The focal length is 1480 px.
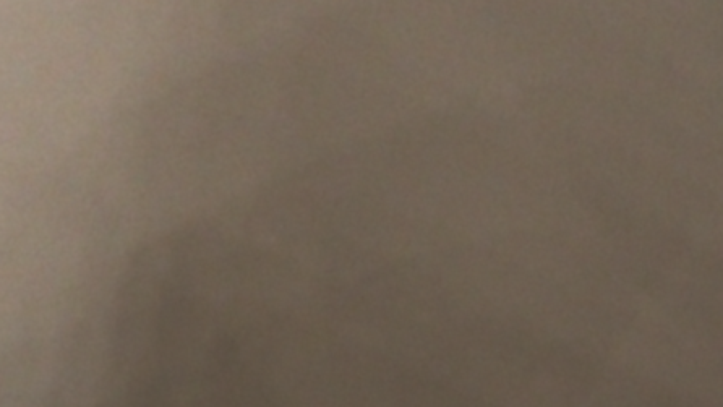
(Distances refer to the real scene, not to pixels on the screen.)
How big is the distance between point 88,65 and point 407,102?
0.079 feet

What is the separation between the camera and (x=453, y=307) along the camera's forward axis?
115 millimetres

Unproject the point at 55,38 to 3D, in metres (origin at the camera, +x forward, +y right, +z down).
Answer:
(0.111, -0.023, -0.012)

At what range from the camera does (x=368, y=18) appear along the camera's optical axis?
0.366ft

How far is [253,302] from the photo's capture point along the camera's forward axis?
0.375ft

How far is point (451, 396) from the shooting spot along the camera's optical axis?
0.116 m

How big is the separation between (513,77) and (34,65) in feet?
0.118

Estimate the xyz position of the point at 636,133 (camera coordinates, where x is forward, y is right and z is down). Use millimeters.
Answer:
(113, 21, -5)

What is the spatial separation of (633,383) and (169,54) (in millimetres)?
44

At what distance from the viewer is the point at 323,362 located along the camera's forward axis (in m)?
0.115

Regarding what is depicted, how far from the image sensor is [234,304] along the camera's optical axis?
114mm

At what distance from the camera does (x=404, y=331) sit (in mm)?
115

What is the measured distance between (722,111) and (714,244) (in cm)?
1.0

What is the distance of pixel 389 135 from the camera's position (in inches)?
4.44

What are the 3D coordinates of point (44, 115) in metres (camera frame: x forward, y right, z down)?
(0.112, -0.024, -0.007)

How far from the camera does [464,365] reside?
11.5 cm

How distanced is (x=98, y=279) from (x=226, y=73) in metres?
0.019
